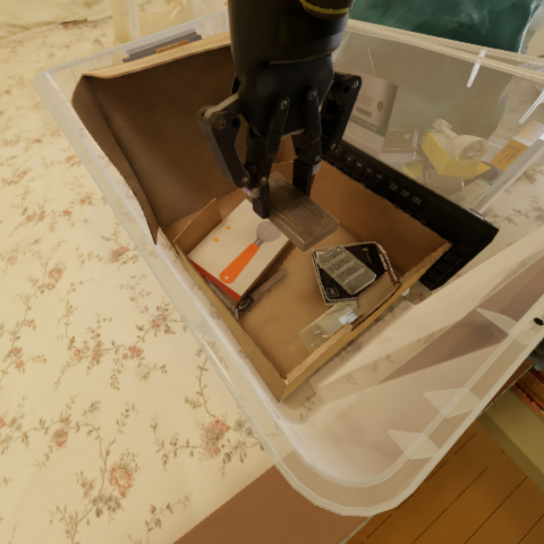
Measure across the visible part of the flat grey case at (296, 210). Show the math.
Real size ≈ 4.6 cm
Edge pixels: (280, 231), (308, 196)
Apparent size = √((308 - 280)² + (231 - 196)²) = 45 px
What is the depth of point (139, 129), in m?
0.409
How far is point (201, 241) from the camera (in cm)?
44.2
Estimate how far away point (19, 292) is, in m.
0.489
